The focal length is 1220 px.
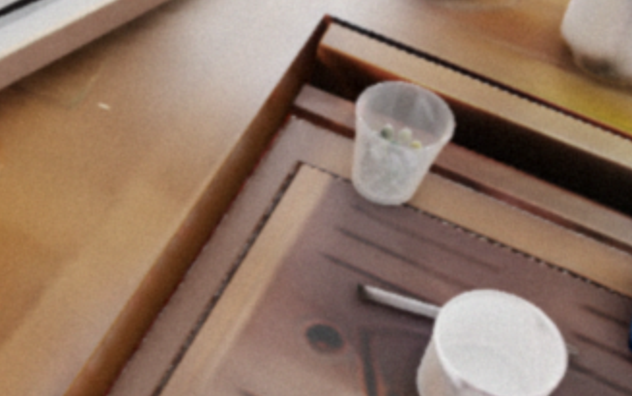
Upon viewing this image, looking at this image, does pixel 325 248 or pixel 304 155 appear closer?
pixel 325 248

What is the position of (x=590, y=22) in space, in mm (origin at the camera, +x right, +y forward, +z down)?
(192, 886, -123)

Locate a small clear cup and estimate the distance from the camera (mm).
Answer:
(402, 109), 844 mm

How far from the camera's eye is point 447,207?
2.814 feet

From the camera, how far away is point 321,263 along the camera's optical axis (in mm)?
798

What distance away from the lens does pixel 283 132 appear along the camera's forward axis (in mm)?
879

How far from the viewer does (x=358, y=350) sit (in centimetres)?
75.5

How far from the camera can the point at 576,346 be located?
79.0 cm

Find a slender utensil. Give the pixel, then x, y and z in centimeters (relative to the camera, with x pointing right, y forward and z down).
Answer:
(389, 300), at (4.6, 77.9, 6.5)

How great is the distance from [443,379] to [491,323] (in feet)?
0.218

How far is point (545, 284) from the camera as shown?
82.2 centimetres

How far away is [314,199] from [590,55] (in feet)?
0.755

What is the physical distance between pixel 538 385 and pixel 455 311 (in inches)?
2.66

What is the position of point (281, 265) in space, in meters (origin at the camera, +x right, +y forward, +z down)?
(-0.023, 0.790, 0.044)

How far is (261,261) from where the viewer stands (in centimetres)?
78.9

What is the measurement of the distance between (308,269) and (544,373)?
0.162 meters

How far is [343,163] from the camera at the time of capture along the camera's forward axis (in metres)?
0.869
